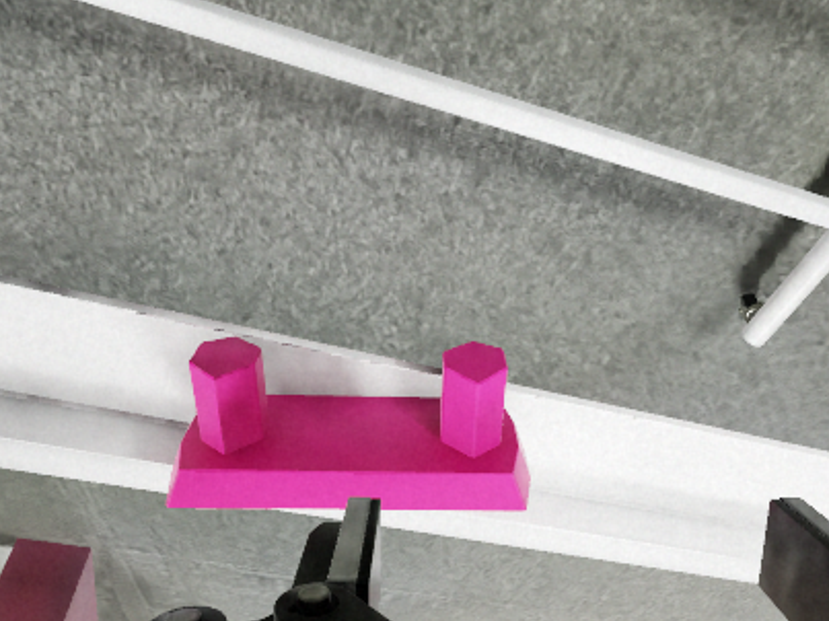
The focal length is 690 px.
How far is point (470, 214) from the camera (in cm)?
101.4
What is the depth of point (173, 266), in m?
1.077
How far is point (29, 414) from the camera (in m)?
0.304
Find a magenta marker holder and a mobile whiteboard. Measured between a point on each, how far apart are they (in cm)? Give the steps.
Magenta marker holder: at (229, 449), depth ~ 27.0 cm
Mobile whiteboard: at (577, 471), depth ~ 36.0 cm
Gap across the image ~ 15.4 cm
Depth gap = 36.0 - 27.0 = 9.0 cm
Total distance = sqrt(gap across the image**2 + depth gap**2) = sqrt(15.4**2 + 9.0**2) = 17.8 cm
